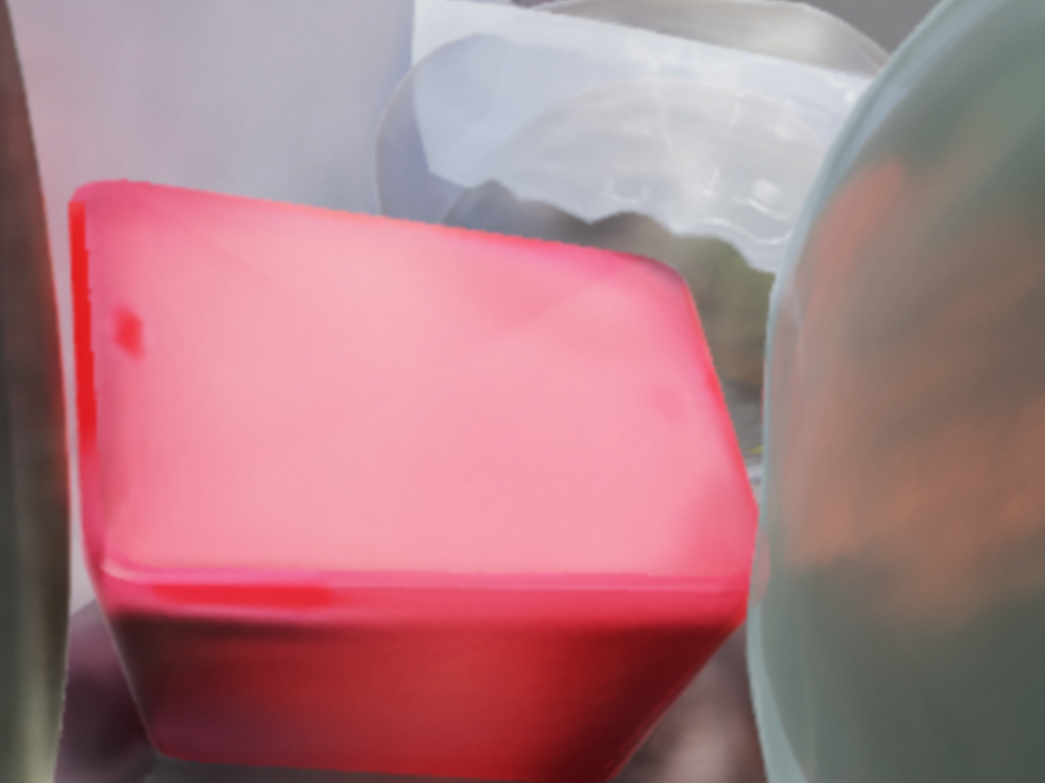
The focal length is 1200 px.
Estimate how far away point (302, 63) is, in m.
0.331
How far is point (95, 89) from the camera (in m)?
0.253
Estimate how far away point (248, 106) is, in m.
0.313
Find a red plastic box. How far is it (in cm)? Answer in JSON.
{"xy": [489, 548], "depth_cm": 17.2}
